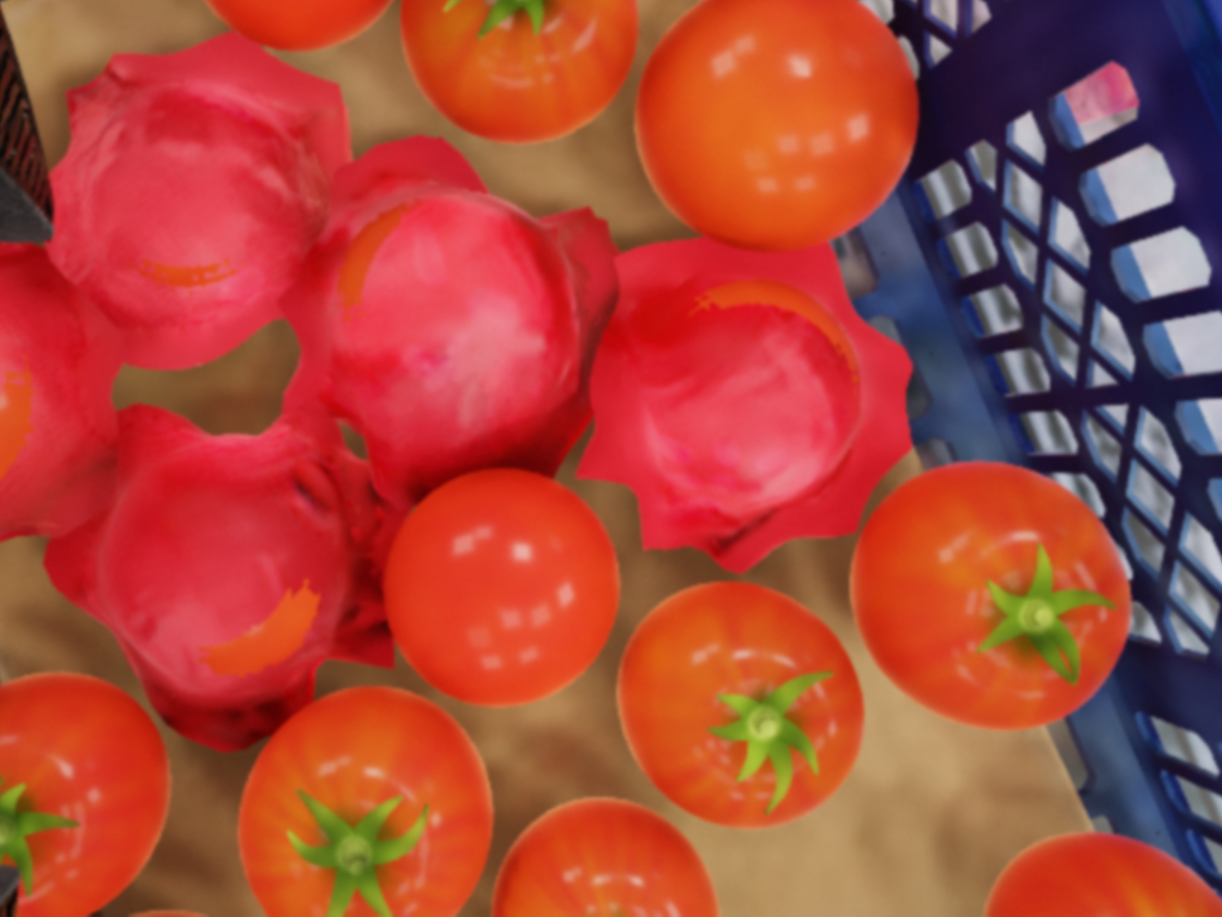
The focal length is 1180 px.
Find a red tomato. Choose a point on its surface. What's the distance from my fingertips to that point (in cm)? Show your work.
Where the fingertips would meet: pixel (66, 543), depth ≈ 19.7 cm
Red tomato: pixel (700, 689), depth ≈ 27.9 cm
Ahead = object depth - fingertip depth = 27.9 - 19.7 = 8.2 cm
Right of the fingertips ≈ 12.2 cm
Down from the fingertips ≈ 4.5 cm
Straight-line distance = sqrt(ahead^2 + right^2 + down^2) = sqrt(8.2^2 + 12.2^2 + 4.5^2) = 15.4 cm
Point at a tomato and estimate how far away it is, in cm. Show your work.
Position in the image: (536, 20)
Edge pixels: (400, 22), (638, 22)
Span in pixels = 638 - 400 = 238 px
Actual span ≈ 6.1 cm
Distance = focal length * actual span / span in pixels = 1180 * 6.1 / 238 = 30.2 cm
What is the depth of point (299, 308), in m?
0.32
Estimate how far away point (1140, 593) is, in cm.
29.8
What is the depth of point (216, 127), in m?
0.29
